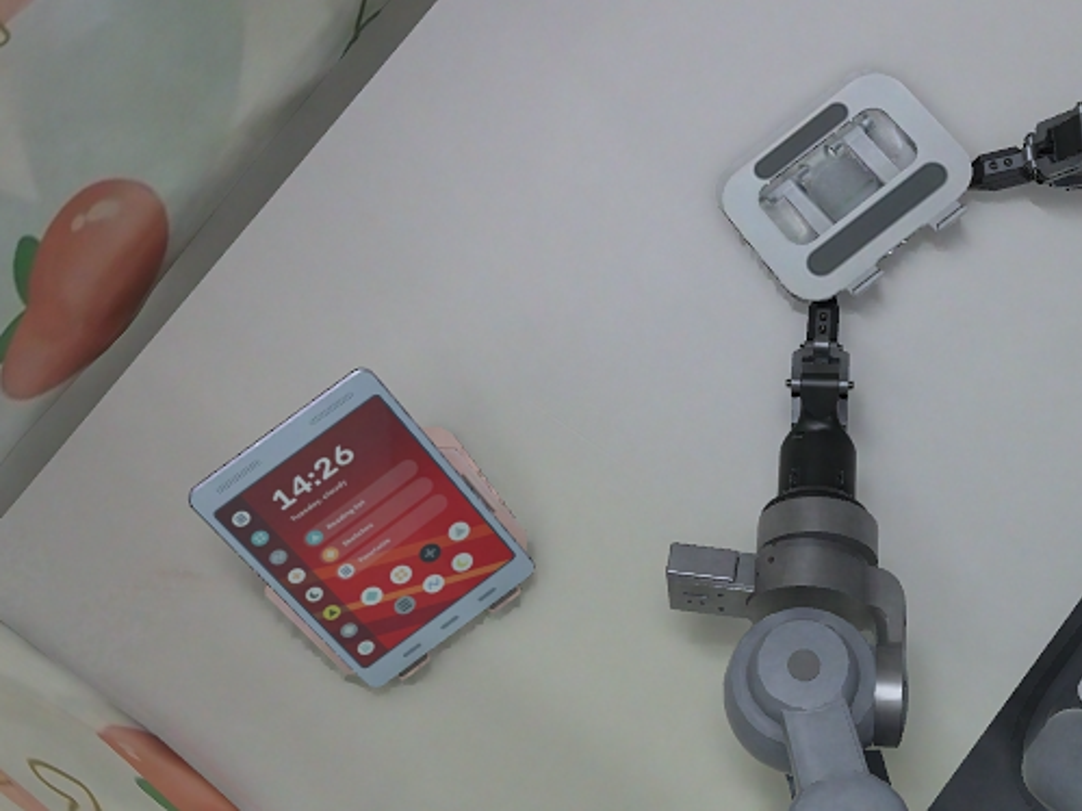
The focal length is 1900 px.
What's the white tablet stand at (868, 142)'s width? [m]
0.15 m.

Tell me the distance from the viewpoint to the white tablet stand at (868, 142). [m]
1.29 m.

